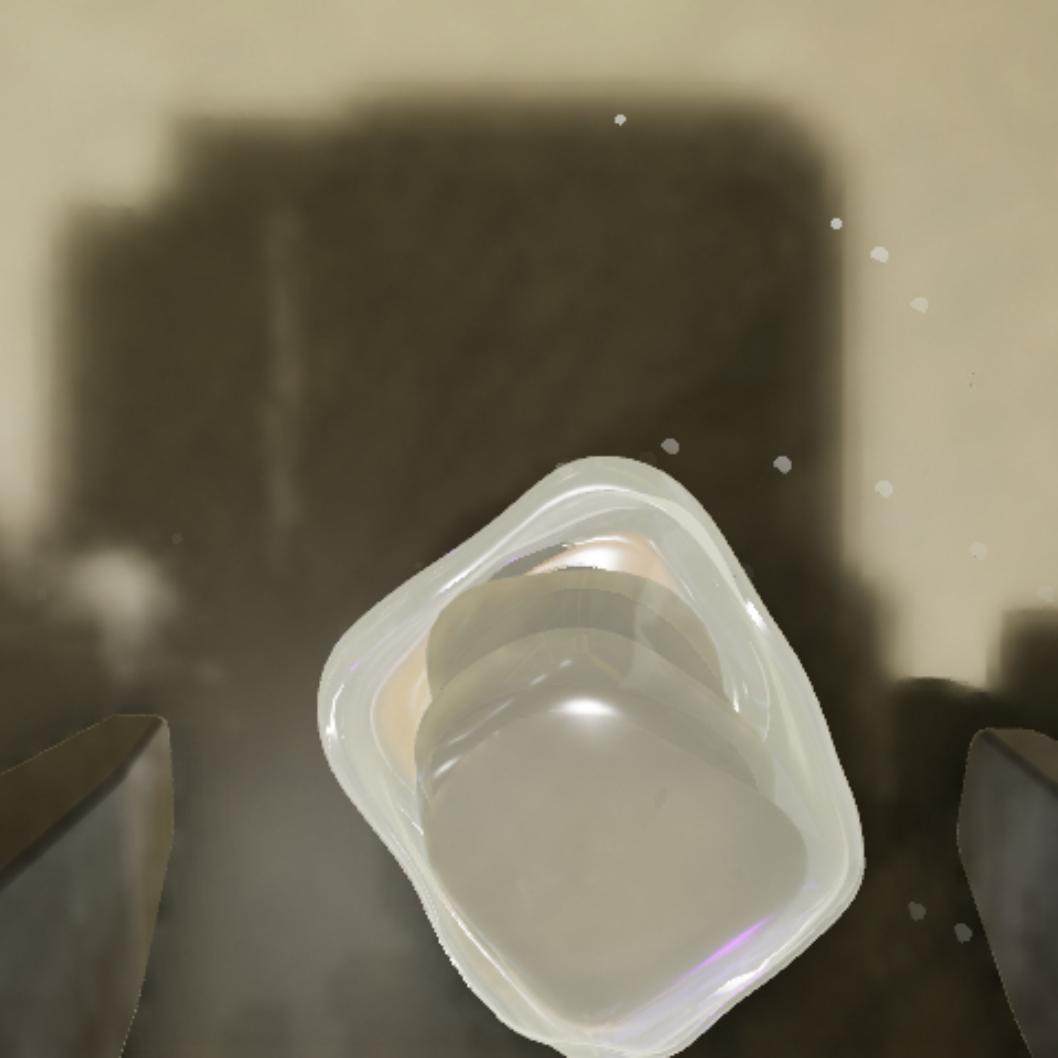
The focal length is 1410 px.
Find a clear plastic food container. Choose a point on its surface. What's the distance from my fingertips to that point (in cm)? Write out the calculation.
Where the fingertips would meet: pixel (564, 788), depth ≈ 11.0 cm
Clear plastic food container: pixel (651, 865), depth ≈ 9.8 cm
Forward = object depth - fingertip depth = 9.8 - 11.0 = -1.2 cm
Right of the fingertips ≈ 0.5 cm
Down from the fingertips ≈ 0.3 cm
Straight-line distance = sqrt(forward^2 + right^2 + down^2) = sqrt((-1.2)^2 + 0.5^2 + 0.3^2) = 1.3 cm
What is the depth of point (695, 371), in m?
0.13
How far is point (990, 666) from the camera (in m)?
0.13
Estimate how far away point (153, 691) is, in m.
0.13
